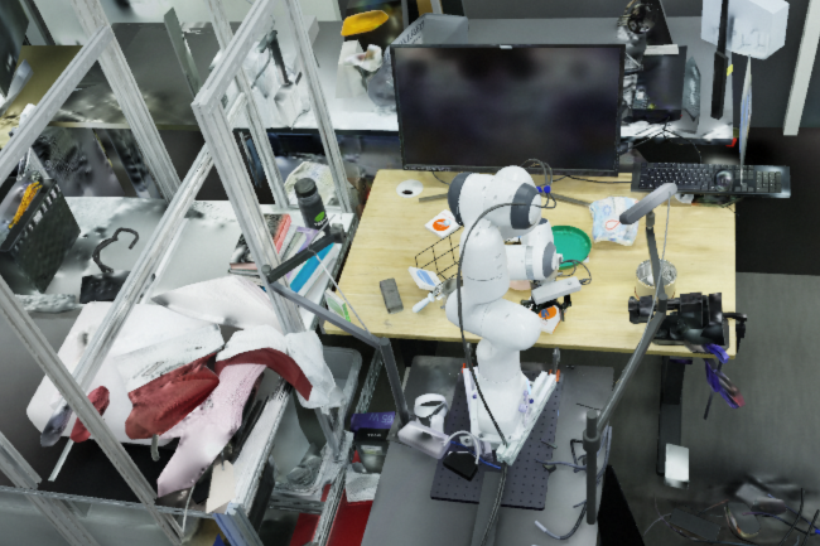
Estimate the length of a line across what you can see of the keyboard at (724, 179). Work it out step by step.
True span ≈ 47.7 cm
Opposite edges: (632, 176), (789, 182)
Span in the image = sqrt((789 - 632)^2 + (182 - 176)^2) = 157 px
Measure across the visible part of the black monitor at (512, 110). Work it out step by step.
True span ≈ 72.4 cm
Opposite edges: (396, 110), (621, 110)
Span in the image = 621 - 396 = 225 px
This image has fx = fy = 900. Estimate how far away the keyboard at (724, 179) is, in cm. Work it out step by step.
Depth = focal length * true span / span in the image = 900 * 47.7 / 157 = 273.4 cm
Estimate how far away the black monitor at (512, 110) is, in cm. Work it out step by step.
Depth = focal length * true span / span in the image = 900 * 72.4 / 225 = 289.6 cm
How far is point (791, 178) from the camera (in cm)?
396.9
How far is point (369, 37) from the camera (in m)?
3.381
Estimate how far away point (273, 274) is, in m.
2.465
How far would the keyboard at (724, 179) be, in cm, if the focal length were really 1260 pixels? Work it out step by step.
Depth = focal length * true span / span in the image = 1260 * 47.7 / 157 = 382.8 cm
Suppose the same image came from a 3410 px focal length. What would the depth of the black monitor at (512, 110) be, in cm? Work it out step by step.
Depth = focal length * true span / span in the image = 3410 * 72.4 / 225 = 1097.3 cm
